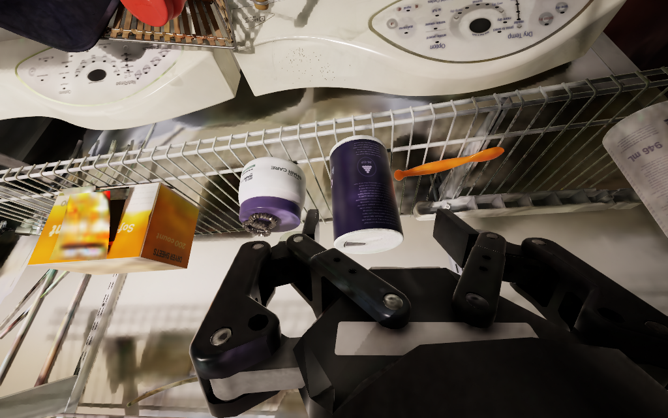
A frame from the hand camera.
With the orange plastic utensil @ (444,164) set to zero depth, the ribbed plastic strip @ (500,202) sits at 10 centimetres.
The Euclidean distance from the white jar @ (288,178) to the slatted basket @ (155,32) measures 34 centimetres.
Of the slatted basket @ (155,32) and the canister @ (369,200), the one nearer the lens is the canister.
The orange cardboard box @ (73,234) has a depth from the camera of 36 centimetres.
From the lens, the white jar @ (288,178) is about 34 centimetres away.
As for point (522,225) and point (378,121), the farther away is point (378,121).
